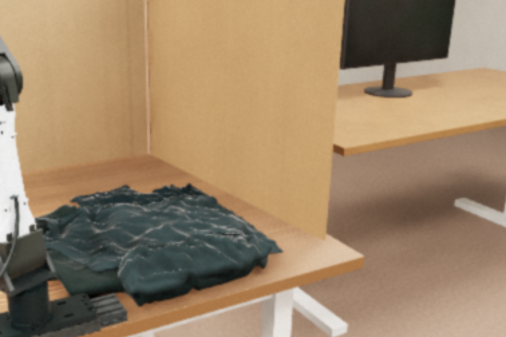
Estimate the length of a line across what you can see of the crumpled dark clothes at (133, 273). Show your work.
Physical size ≈ 37.8 cm
Edges: (60, 282), (267, 257)
Apparent size = √((267 − 60)² + (282 − 257)²) = 209 px
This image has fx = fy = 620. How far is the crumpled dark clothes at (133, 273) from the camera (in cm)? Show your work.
Depth = focal length × physical size ÷ apparent size = 620 × 37.8 ÷ 209 = 112.1 cm
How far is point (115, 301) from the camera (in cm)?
103.1
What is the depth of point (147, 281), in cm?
103.5
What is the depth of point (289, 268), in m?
1.18
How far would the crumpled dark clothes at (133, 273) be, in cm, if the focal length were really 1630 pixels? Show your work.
Depth = focal length × physical size ÷ apparent size = 1630 × 37.8 ÷ 209 = 294.8 cm
